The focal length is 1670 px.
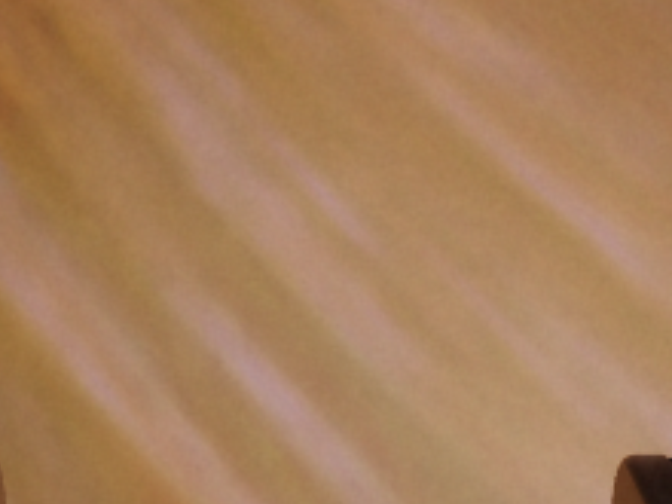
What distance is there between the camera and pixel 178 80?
0.20m

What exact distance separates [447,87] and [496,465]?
0.05m

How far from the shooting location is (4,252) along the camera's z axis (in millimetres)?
195

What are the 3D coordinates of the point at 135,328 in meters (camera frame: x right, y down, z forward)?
(-0.023, 0.009, 0.190)

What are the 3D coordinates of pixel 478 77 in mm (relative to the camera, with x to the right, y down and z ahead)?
(17, -21, 201)

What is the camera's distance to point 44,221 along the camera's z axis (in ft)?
0.65

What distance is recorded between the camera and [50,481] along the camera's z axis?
0.602 feet

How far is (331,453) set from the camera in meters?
0.18

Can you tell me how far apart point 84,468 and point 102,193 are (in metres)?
0.03

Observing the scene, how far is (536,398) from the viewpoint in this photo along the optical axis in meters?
0.18

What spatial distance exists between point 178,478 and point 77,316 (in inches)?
0.91

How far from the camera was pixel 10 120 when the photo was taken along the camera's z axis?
7.96 inches

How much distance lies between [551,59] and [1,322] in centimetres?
7.2

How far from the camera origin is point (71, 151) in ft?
0.66

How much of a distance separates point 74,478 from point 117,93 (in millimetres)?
48

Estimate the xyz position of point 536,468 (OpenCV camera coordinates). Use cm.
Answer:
(2.2, 2.3, 18.1)

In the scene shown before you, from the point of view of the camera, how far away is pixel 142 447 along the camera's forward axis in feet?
0.61
